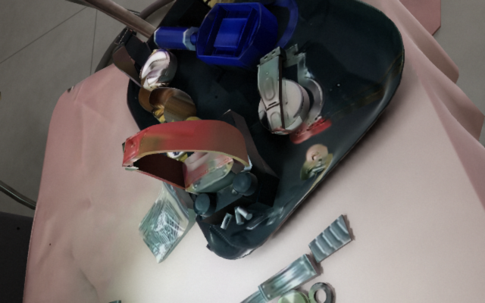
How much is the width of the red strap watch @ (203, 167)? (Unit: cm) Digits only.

7.0

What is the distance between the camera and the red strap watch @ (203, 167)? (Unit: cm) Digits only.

29.1

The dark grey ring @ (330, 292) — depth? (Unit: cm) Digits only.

26.7

